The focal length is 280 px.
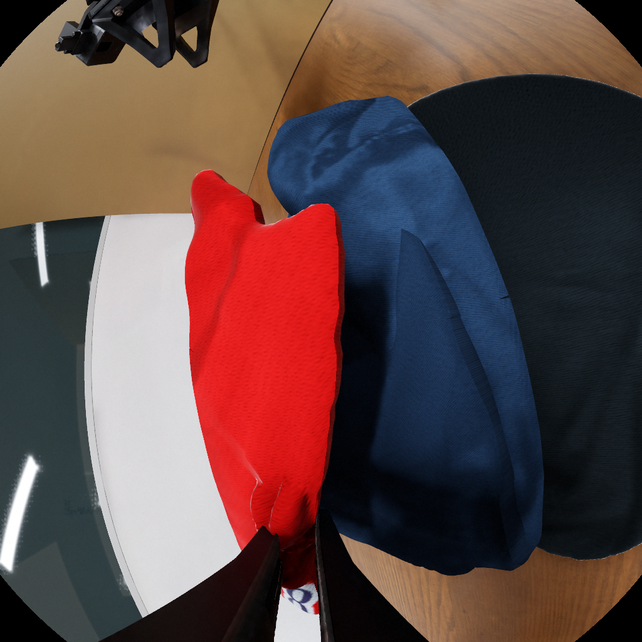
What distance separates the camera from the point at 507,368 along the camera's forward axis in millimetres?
93

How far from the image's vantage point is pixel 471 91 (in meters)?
0.114

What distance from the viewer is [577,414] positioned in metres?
0.095

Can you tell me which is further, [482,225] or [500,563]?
[482,225]

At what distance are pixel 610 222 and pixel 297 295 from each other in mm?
138

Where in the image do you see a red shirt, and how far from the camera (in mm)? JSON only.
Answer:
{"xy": [293, 381], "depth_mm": 65}

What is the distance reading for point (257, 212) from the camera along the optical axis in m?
0.075

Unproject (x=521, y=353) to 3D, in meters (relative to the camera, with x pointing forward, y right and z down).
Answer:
(0.093, 0.081, 0.013)

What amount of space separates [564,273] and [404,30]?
283 mm

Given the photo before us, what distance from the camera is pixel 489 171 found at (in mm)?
122

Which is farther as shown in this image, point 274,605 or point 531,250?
point 531,250

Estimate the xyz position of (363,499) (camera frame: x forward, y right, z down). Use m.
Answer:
(0.144, 0.026, 0.107)

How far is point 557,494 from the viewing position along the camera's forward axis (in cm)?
9.6

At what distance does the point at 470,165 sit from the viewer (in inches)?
5.16

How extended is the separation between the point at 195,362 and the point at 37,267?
2.682ft

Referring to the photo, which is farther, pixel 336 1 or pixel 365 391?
pixel 336 1

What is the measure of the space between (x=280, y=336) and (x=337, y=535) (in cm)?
5.7

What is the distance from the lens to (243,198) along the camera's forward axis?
0.236 feet
